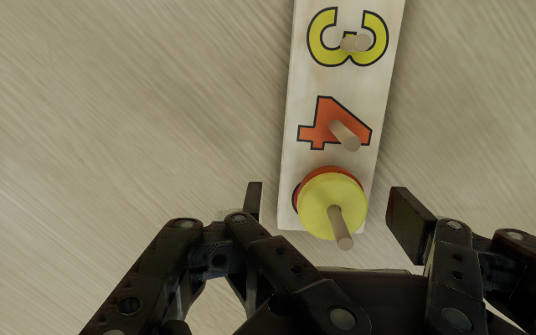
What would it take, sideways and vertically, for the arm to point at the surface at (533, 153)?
5.2 in right and 0.5 in up to line up with the surface at (533, 153).
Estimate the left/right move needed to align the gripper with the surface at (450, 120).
Approximately 3.1 in right.
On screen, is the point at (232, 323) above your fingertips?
No.
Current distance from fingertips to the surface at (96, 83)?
5.5 in away.
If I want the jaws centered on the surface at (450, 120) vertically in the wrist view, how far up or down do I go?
1.4 in up in the tool frame.
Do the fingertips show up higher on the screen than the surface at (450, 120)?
No.
